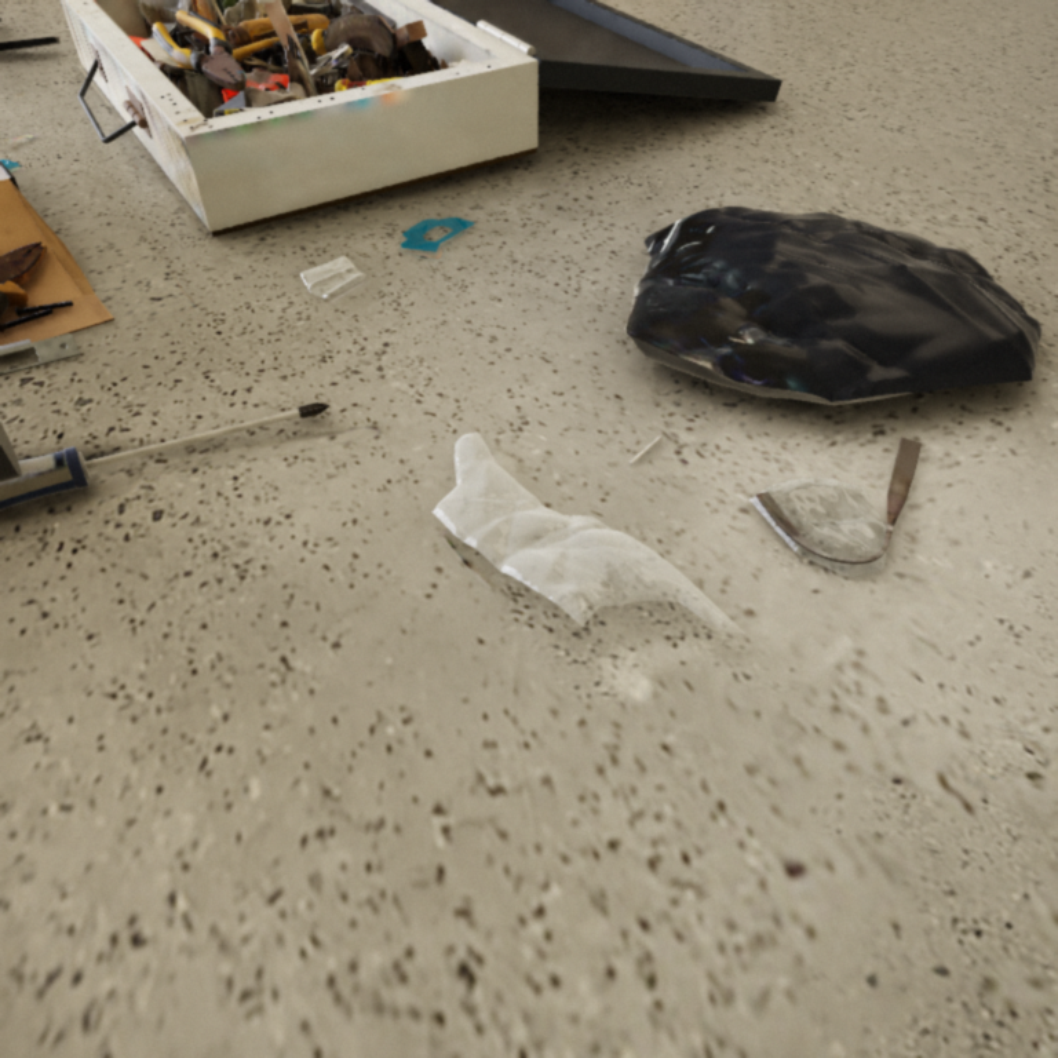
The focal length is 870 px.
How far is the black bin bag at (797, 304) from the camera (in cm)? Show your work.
True size ≈ 27.4 cm
Edge pixels: (635, 284), (1041, 335)
Apparent size = √((1041 − 635)² + (335 − 284)²) = 409 px
Depth = focal length × true size / apparent size = 870 × 27.4 / 409 = 58.3 cm
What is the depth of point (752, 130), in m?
0.909
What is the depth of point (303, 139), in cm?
70.6
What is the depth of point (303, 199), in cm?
73.6
